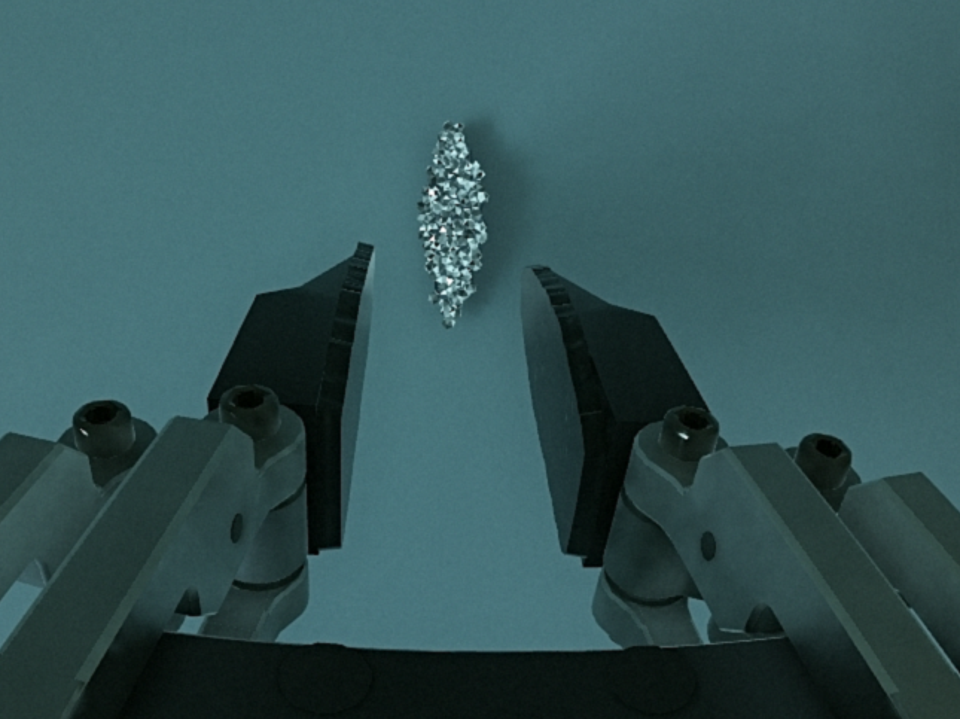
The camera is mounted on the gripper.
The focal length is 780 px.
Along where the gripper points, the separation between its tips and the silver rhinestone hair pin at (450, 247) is 0.023 m.
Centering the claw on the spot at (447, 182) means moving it 0.001 m to the right and 0.008 m up.
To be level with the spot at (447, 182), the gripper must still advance 0.032 m.
